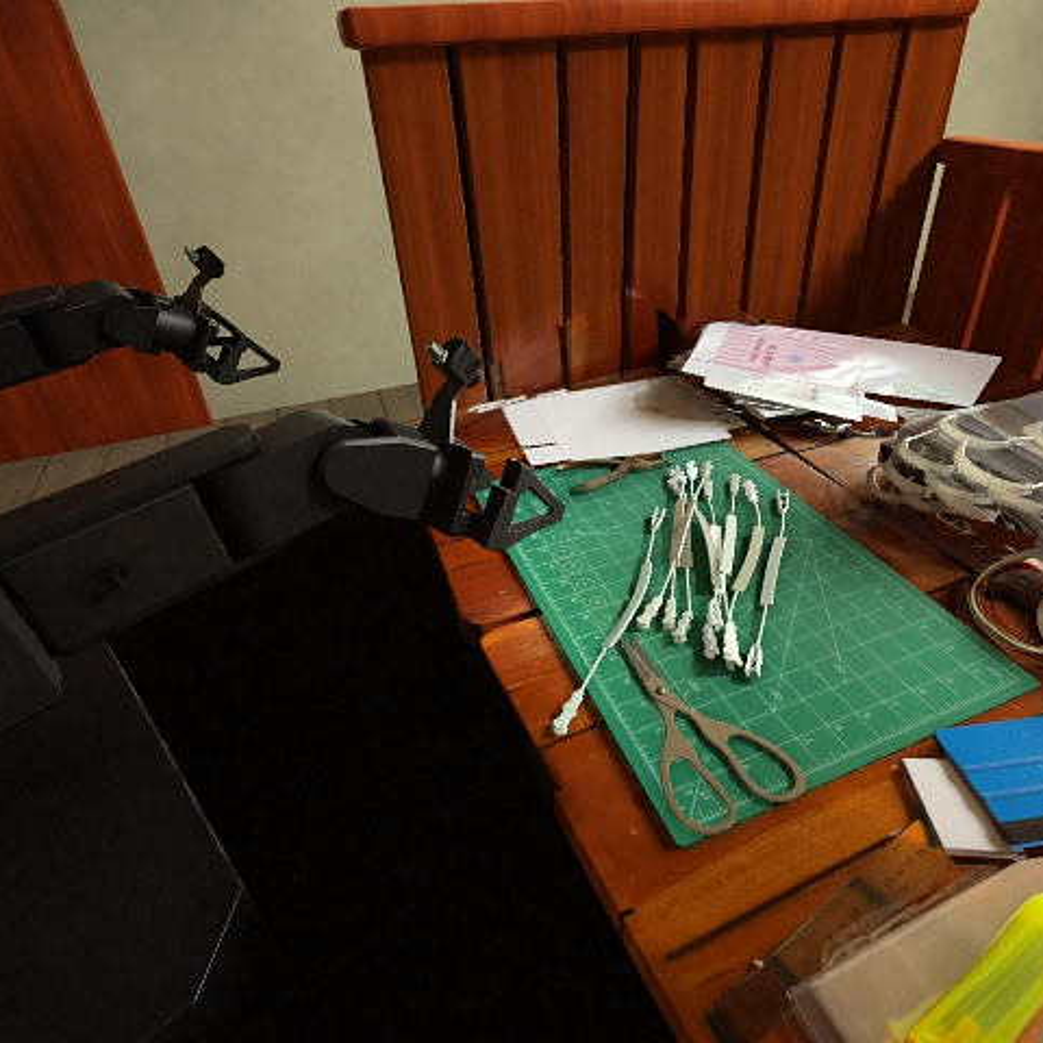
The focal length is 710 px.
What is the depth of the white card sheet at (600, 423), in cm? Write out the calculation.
Real span ≈ 26.3 cm
Edge pixels: (517, 437), (720, 404)
Span in the image = √((720 − 517)² + (437 − 404)²) = 206 px
Depth = focal length × real span / span in the image = 710 × 26.3 / 206 = 90.6 cm
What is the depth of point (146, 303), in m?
0.823
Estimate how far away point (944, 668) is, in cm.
52.9
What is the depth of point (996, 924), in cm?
37.2
